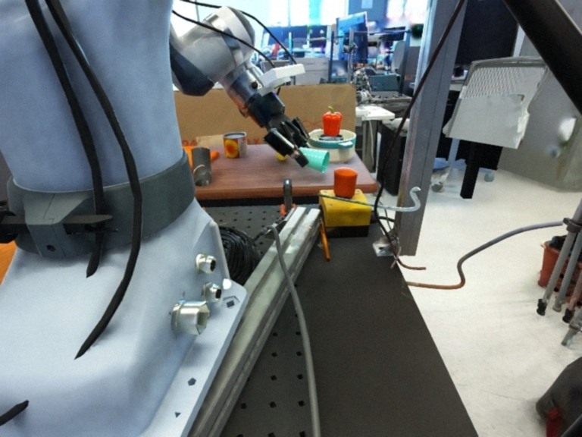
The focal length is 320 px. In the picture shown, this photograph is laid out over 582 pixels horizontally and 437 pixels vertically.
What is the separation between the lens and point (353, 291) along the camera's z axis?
1.369ft

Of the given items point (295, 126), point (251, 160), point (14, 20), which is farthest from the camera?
point (251, 160)

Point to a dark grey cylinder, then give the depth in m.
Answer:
(199, 179), 0.717 m

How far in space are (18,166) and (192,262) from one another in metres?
0.120

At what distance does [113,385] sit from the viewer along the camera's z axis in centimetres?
17.6

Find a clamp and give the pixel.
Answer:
(288, 199)

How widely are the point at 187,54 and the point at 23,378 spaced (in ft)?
1.747

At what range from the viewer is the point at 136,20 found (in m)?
0.176

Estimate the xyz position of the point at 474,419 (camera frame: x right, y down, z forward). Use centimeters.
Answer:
(56.4, 61.8, 97.8)

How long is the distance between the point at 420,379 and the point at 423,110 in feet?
0.953

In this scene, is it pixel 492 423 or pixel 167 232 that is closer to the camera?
pixel 167 232

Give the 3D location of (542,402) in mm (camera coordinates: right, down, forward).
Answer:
(752, 549, 951)

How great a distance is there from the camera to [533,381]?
108.4cm

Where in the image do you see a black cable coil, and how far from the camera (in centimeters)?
(233, 251), 41.0 centimeters

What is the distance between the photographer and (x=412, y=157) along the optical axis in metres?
0.400

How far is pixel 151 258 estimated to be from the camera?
209 mm

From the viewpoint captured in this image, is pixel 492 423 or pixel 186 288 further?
pixel 492 423

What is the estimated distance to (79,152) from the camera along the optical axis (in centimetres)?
18.1

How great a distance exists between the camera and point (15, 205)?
0.195 m

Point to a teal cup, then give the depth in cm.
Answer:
(321,158), 68.3 cm

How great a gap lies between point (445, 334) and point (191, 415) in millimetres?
1301
